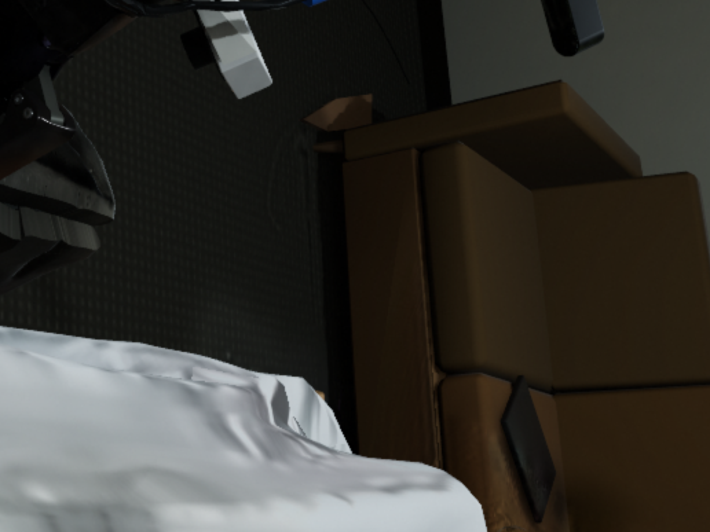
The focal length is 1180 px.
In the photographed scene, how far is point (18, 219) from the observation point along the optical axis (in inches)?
25.71

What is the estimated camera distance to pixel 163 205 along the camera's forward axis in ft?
8.354

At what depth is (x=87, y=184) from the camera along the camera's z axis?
2.271ft

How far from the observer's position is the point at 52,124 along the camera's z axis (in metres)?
0.524

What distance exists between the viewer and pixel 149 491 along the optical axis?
0.393 m

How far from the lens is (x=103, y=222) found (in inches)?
28.42

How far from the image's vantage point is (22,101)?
521 millimetres

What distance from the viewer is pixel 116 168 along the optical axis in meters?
2.407
